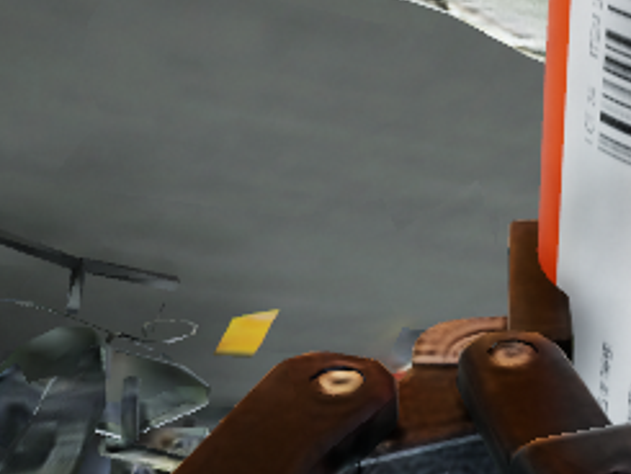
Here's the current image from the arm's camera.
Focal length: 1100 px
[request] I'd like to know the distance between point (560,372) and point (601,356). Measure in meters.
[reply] It's about 0.021 m.
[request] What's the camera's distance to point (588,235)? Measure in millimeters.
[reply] Approximately 126 mm.
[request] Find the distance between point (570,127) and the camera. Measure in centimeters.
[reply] It's about 12.3 cm away.
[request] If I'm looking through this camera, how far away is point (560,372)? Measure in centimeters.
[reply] Around 11.4 cm.
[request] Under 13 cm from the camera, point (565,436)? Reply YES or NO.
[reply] YES.
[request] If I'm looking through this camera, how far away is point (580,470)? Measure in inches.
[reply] 3.6 in.
